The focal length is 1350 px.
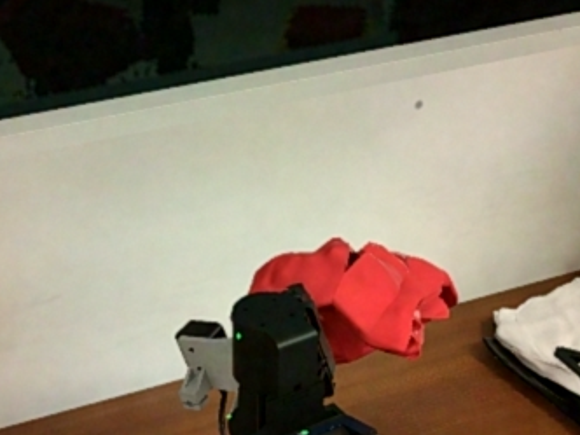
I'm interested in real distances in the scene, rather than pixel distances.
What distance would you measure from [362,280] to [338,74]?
485 millimetres

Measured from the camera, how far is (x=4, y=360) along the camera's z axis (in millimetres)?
1611

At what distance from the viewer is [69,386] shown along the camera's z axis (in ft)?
5.490

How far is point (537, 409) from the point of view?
5.621 feet

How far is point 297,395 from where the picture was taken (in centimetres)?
104.1

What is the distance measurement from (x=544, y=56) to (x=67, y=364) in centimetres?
74.4

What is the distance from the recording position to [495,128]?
1825mm

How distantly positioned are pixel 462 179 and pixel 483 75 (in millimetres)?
147

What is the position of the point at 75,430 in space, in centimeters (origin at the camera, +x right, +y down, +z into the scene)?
(-26.4, 26.3, 165.0)

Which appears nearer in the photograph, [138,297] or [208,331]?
[208,331]

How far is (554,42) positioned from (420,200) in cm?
27.2

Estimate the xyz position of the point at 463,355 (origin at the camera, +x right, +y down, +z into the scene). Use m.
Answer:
(0.231, 0.184, 1.817)

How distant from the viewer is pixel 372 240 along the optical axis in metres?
1.808

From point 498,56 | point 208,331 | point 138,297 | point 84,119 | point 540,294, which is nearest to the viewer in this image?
point 208,331

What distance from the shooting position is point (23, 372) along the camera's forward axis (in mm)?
1632

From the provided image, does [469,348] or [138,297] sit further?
[469,348]

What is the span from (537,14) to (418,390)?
20.77 inches

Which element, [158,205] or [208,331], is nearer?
[208,331]

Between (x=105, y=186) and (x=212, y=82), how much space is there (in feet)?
0.603

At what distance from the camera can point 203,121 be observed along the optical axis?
1600 mm

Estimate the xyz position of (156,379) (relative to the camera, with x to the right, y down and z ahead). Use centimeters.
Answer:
(-17.2, 21.0, 173.5)

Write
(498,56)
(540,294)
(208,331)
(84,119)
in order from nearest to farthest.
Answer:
(208,331), (84,119), (498,56), (540,294)

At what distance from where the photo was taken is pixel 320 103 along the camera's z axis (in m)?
1.671
